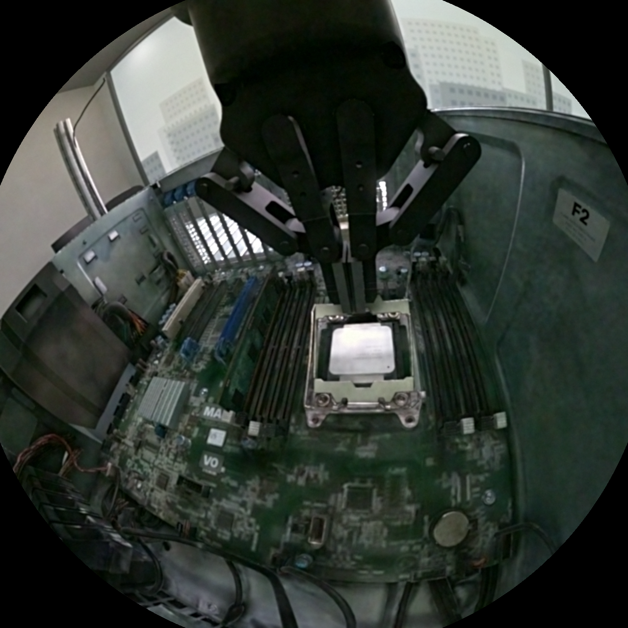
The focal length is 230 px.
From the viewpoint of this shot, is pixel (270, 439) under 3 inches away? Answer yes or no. no
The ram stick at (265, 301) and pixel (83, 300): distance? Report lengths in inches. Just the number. 6.6
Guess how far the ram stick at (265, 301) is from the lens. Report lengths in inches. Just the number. 7.3
